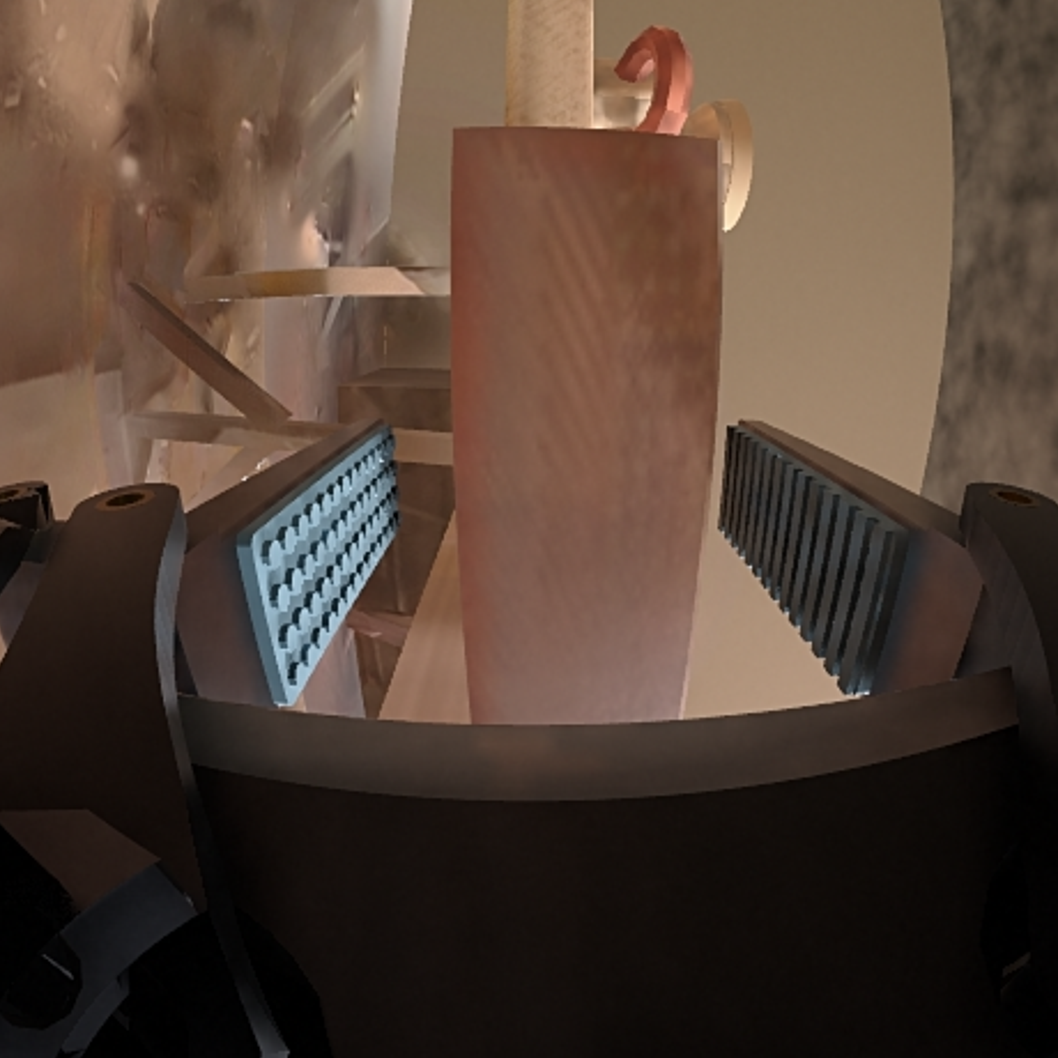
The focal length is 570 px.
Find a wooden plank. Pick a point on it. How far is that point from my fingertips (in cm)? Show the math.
Where the fingertips would meet: pixel (561, 470), depth ≈ 11.8 cm
Wooden plank: pixel (587, 341), depth ≈ 9.1 cm
Ahead = object depth - fingertip depth = 9.1 - 11.8 = -2.7 cm
Right of the fingertips ≈ 0.4 cm
Down from the fingertips ≈ -2.1 cm
Distance = √(ahead² + right² + down²) = √((-2.7)² + 0.4² + (-2.1)²) = 3.4 cm
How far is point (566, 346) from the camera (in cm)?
9.1
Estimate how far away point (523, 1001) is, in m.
0.012
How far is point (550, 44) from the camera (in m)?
0.241
